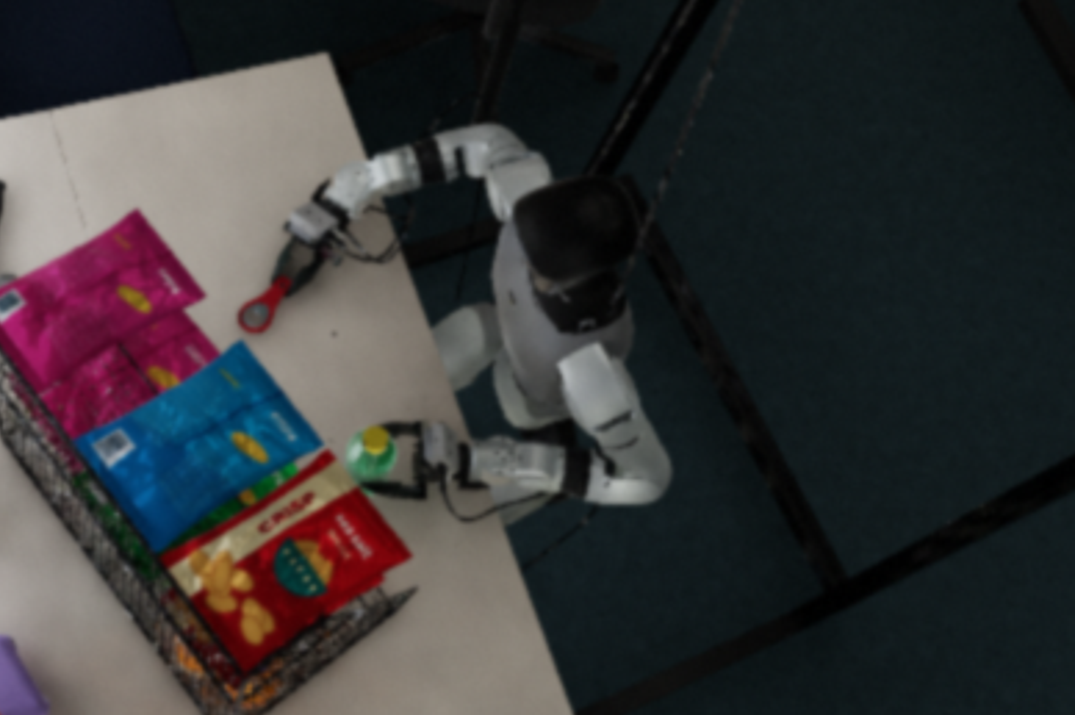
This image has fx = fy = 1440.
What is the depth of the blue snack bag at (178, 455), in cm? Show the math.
Actual size ≈ 20.6 cm
Edges: (116, 495), (282, 389)
Size in the image = √((282 - 116)² + (495 - 389)²) = 197 px
Depth = focal length × actual size / size in the image = 1440 × 20.6 / 197 = 150.6 cm
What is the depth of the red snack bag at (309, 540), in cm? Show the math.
Actual size ≈ 20.6 cm
Edges: (202, 614), (368, 500)
Size in the image = √((368 - 202)² + (614 - 500)²) = 201 px
Depth = focal length × actual size / size in the image = 1440 × 20.6 / 201 = 147.6 cm
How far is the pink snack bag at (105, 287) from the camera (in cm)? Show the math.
Actual size ≈ 20.9 cm
Edges: (2, 349), (171, 249)
Size in the image = √((171 - 2)² + (349 - 249)²) = 196 px
Depth = focal length × actual size / size in the image = 1440 × 20.9 / 196 = 153.6 cm
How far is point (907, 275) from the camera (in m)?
3.12
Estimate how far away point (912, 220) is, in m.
3.17
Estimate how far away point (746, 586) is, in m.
2.79
